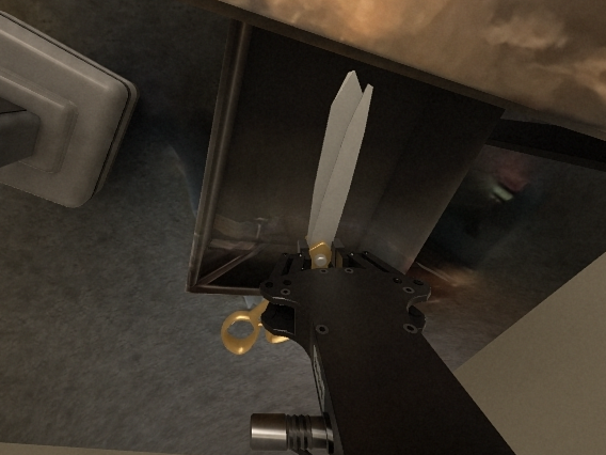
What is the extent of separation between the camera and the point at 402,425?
3.09 inches

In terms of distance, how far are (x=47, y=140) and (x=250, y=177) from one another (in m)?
0.85

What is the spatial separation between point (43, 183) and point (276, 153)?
1011mm

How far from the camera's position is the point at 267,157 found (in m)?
0.34

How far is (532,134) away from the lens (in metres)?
0.65

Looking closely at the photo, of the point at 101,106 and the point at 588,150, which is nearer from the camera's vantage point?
the point at 588,150

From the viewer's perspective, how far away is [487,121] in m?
0.31

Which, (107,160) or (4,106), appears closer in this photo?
(4,106)

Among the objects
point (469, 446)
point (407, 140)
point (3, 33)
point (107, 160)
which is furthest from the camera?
point (107, 160)

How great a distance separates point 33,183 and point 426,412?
1.24 m

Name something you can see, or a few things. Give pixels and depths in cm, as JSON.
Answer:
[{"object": "large shears", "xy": [346, 114], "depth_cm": 14.6}]

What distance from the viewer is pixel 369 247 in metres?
0.47

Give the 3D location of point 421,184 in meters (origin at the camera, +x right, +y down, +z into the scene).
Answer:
(0.169, -0.068, 0.383)

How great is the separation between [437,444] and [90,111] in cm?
105.6

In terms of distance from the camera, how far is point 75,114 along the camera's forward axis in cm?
63.6

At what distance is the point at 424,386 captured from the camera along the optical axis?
0.09 metres

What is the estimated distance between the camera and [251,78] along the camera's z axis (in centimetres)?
28.2

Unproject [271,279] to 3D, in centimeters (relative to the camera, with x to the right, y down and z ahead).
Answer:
(-2.0, 2.9, 13.9)
